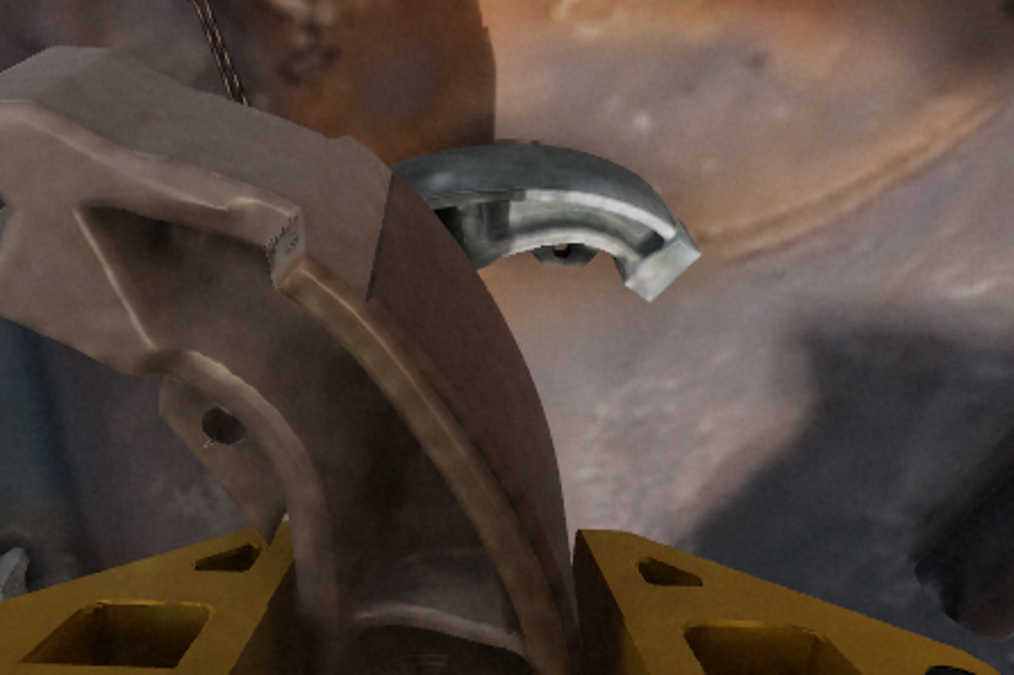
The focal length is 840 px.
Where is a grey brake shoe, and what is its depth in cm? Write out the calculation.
Position in the image: (658, 251)
Endpoints: (536, 259), (557, 147)
Apparent size = sqrt((557 - 536)^2 + (259 - 147)^2) = 114 px
Real size ≈ 2.5 cm
Depth = focal length * real size / apparent size = 840 * 2.5 / 114 = 18.4 cm
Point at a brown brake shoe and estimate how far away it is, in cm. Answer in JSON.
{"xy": [399, 594], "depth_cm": 7.4}
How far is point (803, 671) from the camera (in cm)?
6.8
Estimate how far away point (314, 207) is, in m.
0.057
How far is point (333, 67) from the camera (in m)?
0.185
